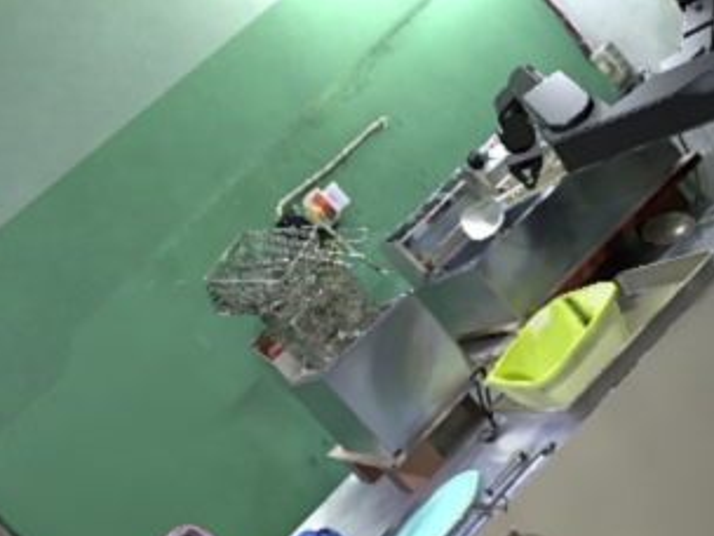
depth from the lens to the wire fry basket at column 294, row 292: 197 cm.
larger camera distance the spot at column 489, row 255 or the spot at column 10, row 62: The spot at column 10, row 62.
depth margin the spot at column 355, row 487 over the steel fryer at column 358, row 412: 44 cm.
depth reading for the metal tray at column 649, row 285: 190 cm.
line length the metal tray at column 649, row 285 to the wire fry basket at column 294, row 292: 75 cm.
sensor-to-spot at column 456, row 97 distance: 270 cm.
